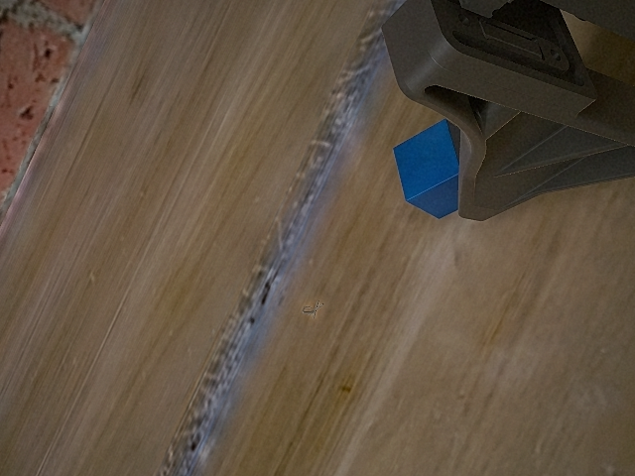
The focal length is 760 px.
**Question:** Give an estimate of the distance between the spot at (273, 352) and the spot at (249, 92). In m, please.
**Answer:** 0.145 m

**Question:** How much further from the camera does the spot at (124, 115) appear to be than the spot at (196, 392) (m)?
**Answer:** 0.110 m

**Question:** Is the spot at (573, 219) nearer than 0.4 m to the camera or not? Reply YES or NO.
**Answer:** YES

